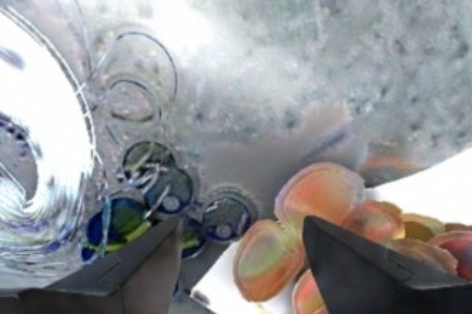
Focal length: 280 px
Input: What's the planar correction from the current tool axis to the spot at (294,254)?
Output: right: 3.4 cm and down: 4.2 cm
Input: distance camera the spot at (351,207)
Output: 15.9 cm
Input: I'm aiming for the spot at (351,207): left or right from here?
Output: right
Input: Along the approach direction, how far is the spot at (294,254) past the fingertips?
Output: 4.3 cm
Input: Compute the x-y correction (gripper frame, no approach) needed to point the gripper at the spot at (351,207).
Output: right: 6.5 cm and down: 1.4 cm
